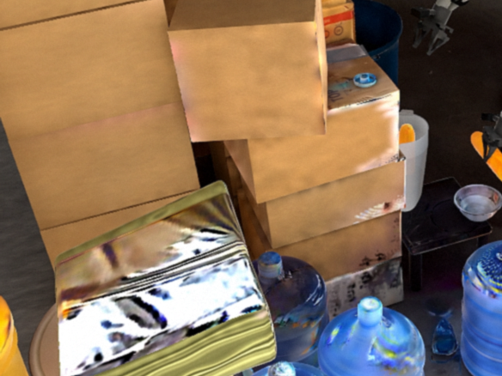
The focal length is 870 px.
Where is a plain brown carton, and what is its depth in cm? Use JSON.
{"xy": [245, 57], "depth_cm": 196.6}
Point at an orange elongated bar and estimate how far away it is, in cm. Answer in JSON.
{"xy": [498, 166], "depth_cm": 248.9}
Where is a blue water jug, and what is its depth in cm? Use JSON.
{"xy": [497, 350], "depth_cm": 230.6}
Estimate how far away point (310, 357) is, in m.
2.287
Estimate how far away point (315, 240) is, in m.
2.439
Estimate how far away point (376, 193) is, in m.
2.413
